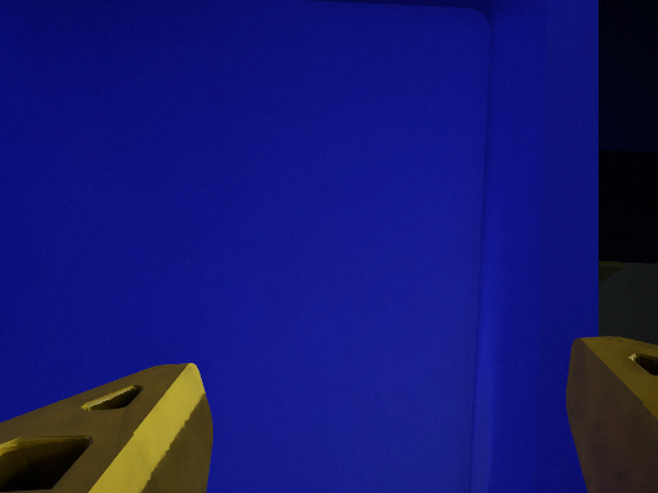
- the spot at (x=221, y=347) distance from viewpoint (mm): 373
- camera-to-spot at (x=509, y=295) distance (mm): 233
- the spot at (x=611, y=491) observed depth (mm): 81
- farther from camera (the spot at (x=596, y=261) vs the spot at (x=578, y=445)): spot at (x=596, y=261)
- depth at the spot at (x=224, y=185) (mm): 405
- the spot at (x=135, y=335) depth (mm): 379
